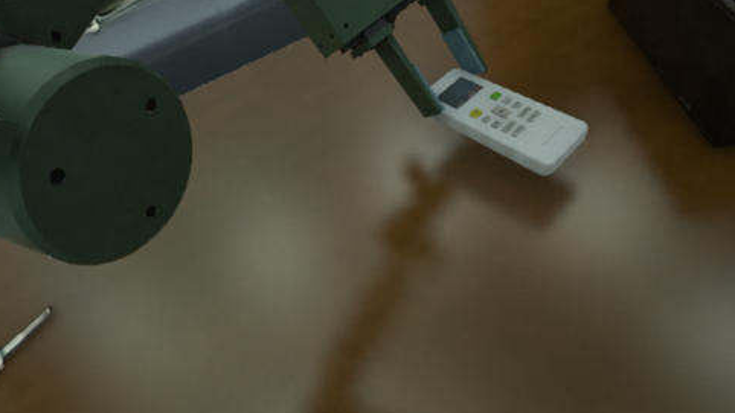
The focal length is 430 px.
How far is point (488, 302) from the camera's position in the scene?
1.033 feet

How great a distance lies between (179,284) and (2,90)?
1.035 ft

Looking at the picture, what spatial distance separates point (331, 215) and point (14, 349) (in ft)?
1.032

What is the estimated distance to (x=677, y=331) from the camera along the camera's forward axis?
27.8cm

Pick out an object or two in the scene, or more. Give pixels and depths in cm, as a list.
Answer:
- white remote control (516,133): 34.2 cm

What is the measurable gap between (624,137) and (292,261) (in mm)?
305

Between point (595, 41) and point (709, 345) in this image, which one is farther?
point (595, 41)

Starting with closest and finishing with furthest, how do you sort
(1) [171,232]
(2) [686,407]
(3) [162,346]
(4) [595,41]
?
(2) [686,407] < (3) [162,346] < (1) [171,232] < (4) [595,41]

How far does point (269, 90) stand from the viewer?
0.553 metres

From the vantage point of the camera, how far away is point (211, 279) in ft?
1.258

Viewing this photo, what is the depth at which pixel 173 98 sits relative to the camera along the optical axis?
5.38 inches

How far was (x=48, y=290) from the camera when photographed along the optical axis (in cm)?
42.2

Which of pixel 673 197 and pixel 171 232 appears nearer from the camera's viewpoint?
pixel 673 197

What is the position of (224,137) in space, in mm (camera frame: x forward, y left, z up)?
(511, 175, 84)

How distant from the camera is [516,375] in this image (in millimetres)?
282

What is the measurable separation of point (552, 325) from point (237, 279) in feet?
0.826

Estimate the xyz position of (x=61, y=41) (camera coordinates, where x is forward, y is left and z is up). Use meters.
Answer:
(0.181, 0.136, 0.073)

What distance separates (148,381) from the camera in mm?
336
